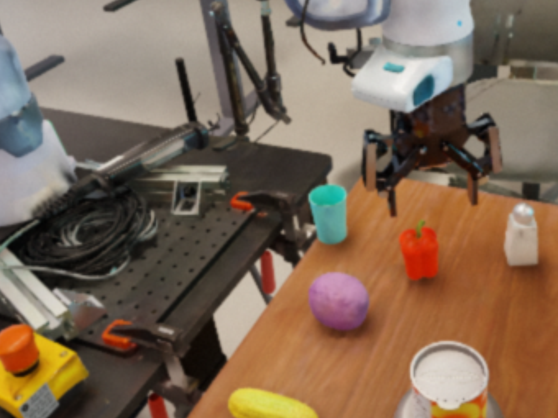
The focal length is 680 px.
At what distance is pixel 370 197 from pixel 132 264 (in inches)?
13.09

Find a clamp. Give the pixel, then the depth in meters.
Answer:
(169, 389), 0.817 meters

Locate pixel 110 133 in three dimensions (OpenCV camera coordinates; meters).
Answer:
(-0.299, -0.139, 1.262)

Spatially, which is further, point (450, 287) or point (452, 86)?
point (450, 287)

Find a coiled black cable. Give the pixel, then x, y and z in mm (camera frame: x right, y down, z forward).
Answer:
[94, 256], at (-231, 57, 910)

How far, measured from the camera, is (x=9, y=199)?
0.94 m

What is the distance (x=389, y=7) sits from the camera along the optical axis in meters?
0.58

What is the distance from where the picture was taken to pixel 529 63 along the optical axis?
1.70m

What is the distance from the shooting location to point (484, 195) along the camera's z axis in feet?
3.05

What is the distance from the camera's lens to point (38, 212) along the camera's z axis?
3.139 ft

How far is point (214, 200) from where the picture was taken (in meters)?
1.01

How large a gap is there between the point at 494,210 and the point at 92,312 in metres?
0.52

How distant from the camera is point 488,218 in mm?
889

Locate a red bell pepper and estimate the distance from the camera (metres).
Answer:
(412, 243), 0.784 metres

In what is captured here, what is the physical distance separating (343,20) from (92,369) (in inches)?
18.82

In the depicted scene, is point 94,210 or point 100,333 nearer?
point 100,333

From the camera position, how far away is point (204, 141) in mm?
1047

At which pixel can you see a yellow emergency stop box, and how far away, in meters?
(9,389), 0.721 meters

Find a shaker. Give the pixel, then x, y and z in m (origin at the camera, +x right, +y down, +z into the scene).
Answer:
(521, 213), at (0.284, 0.007, 0.771)

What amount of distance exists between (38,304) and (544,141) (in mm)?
1097

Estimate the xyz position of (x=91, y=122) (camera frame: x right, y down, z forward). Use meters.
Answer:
(-0.347, -0.166, 1.311)

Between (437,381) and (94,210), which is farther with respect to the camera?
(94,210)
